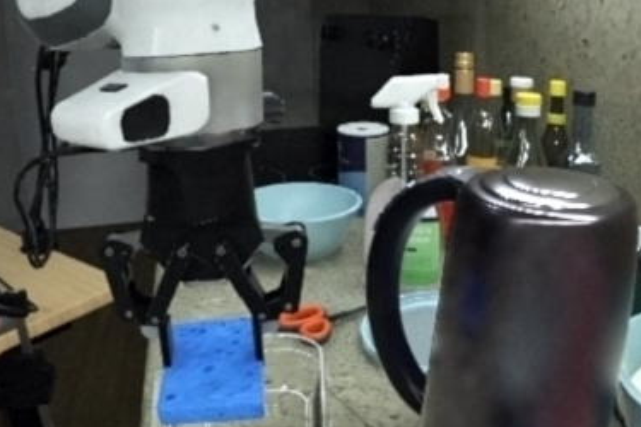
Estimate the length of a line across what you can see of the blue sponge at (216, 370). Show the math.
True span ≈ 7.2 cm
Opposite edges: (162, 375), (263, 367)
Span in pixels = √((263 − 162)² + (375 − 367)²) = 101 px
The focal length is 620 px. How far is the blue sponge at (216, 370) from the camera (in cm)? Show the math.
Distance = focal length × true span ÷ span in pixels = 620 × 7.2 ÷ 101 = 44.2 cm
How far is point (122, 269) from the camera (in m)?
0.403
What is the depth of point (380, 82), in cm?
124.3
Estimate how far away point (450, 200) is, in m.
0.433
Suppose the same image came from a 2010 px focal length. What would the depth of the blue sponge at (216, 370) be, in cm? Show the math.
Distance = focal length × true span ÷ span in pixels = 2010 × 7.2 ÷ 101 = 143.3 cm
